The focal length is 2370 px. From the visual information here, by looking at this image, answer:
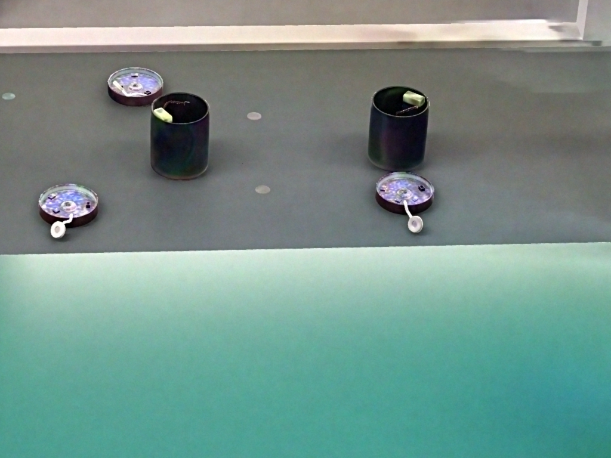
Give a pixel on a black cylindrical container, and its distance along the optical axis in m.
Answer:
(391, 125), 2.482 m

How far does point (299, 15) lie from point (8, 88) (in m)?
0.36

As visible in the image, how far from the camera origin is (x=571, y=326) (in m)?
2.30

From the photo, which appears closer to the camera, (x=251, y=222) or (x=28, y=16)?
(x=251, y=222)

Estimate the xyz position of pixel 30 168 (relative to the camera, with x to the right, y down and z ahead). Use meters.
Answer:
(-0.290, -0.064, 2.493)

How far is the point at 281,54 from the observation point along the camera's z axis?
269.8 cm

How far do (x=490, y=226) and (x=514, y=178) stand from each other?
94 mm

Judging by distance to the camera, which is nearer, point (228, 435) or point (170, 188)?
point (228, 435)

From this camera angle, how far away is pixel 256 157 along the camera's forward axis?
2529mm

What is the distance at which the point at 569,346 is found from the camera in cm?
227.8

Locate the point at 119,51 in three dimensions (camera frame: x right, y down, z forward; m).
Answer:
(-0.212, -0.202, 2.689)

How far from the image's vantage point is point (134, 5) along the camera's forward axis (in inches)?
108.53

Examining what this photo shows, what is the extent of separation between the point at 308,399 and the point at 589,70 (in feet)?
2.25

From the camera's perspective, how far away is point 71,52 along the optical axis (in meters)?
2.68

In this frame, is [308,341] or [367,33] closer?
[308,341]

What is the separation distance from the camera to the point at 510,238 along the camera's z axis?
2.43 metres

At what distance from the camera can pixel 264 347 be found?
225.6 centimetres

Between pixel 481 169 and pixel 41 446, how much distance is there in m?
0.64
